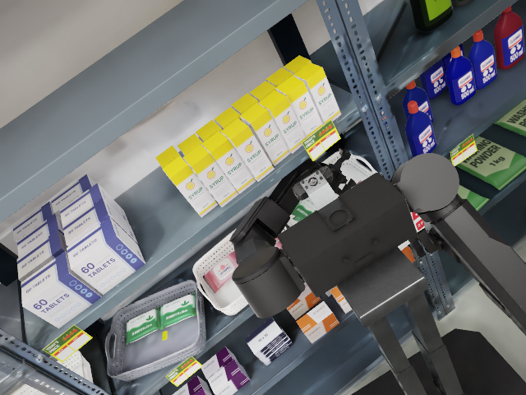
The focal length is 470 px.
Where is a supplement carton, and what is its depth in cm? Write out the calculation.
Pixel: (53, 290)
Endpoints: (39, 269), (74, 317)
Apparent span = √((74 - 39)² + (317 - 269)²) = 59 px
Actual span ≈ 15.6 cm
Depth = focal length · actual span / apparent span = 470 · 15.6 / 59 = 124.3 cm
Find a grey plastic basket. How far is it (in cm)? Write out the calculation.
Pixel: (159, 352)
Endpoints: (105, 352), (204, 312)
Apparent span = √((204 - 105)² + (352 - 312)²) = 107 px
Actual span ≈ 35.4 cm
Depth = focal length · actual span / apparent span = 470 · 35.4 / 107 = 155.5 cm
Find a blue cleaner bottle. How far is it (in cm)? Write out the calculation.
Pixel: (461, 78)
Endpoints: (446, 78), (473, 72)
Apparent span = √((473 - 446)² + (78 - 72)²) = 28 px
Actual span ≈ 9.6 cm
Depth = focal length · actual span / apparent span = 470 · 9.6 / 28 = 161.1 cm
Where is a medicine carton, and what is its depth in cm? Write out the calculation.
Pixel: (210, 174)
Endpoints: (192, 150), (230, 200)
Apparent span = √((230 - 192)² + (200 - 150)²) = 63 px
Actual span ≈ 17.3 cm
Depth = focal length · actual span / apparent span = 470 · 17.3 / 63 = 129.1 cm
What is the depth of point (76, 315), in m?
1.245
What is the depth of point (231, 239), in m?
1.362
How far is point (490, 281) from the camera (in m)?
0.970
